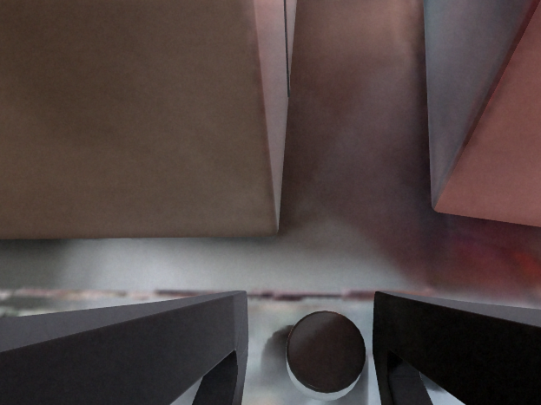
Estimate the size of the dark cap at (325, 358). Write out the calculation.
Real span ≈ 1.8 cm
Edges: (325, 310), (325, 400)
Span in the image = 400 − 310 = 90 px
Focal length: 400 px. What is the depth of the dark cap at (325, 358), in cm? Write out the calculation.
Distance from the camera = focal length × real span / span in the image = 400 × 1.8 / 90 = 8.0 cm
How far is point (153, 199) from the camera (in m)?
0.093
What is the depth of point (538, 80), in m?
0.071
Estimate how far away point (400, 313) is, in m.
0.064
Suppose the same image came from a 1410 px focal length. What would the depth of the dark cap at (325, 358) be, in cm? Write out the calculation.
Distance from the camera = focal length × real span / span in the image = 1410 × 1.8 / 90 = 28.2 cm
